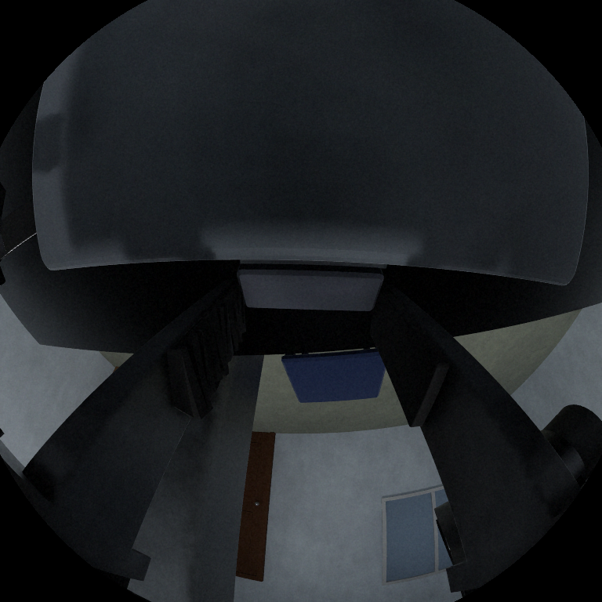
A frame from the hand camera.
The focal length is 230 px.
### Say whether the blue stool at (321, 381) is located less than 1.3 m from the camera that shot this. Reply YES or NO.
YES

### Looking at this photo, would you say the point at (294, 213) is nearer to the camera than the point at (91, 284)? Reply YES or NO.
YES

### Farther one, the point at (168, 484) or the point at (305, 228)? Reply in plain English.
The farther one is the point at (168, 484).

